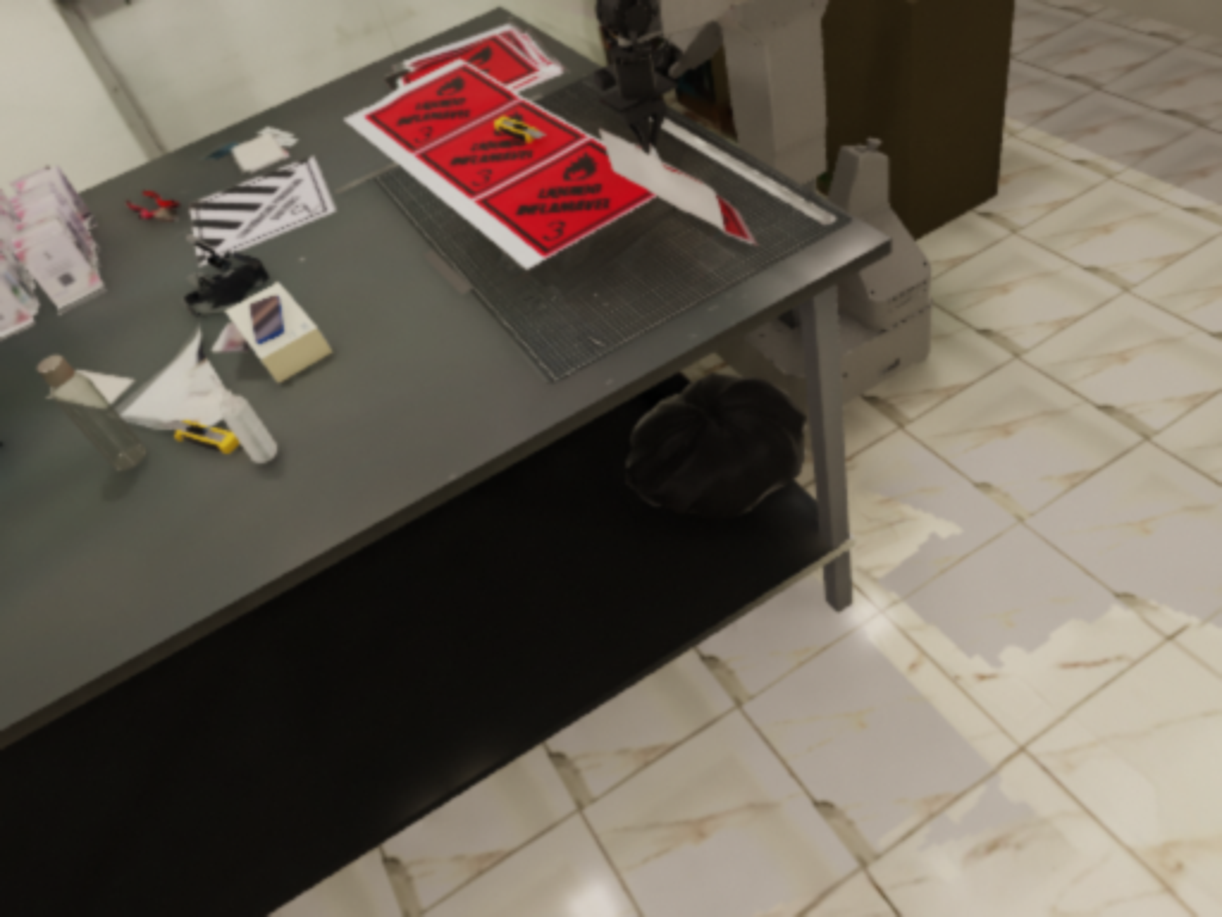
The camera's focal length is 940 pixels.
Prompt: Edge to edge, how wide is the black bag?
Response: approx. 0.41 metres

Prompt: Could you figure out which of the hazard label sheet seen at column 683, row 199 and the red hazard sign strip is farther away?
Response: the red hazard sign strip

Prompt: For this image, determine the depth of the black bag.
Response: approx. 2.13 metres

